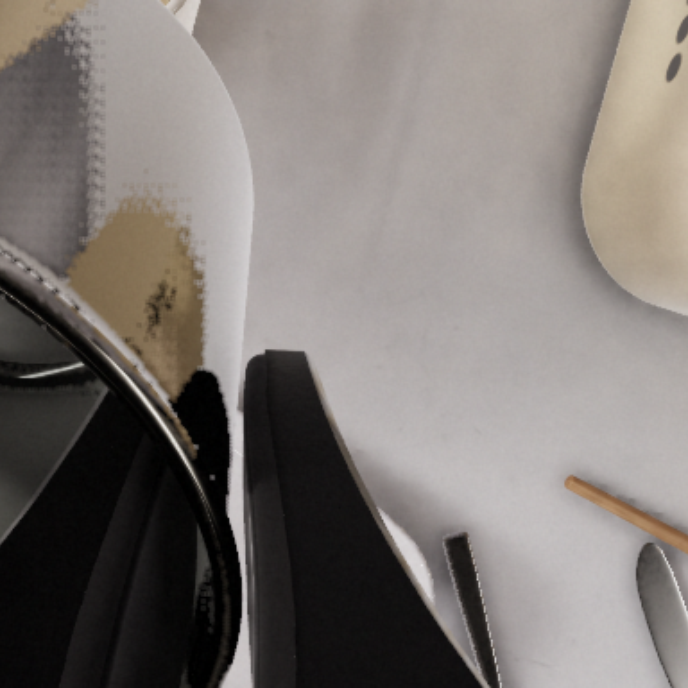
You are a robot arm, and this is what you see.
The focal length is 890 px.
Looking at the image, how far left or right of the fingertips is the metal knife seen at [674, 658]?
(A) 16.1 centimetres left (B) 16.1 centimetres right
B
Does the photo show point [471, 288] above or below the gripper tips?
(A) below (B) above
B
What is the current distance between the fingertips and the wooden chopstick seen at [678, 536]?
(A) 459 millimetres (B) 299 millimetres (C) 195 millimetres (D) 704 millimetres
B
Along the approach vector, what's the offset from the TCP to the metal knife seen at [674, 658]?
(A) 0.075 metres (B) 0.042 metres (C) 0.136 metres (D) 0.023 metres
C
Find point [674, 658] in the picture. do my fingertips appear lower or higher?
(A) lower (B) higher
B
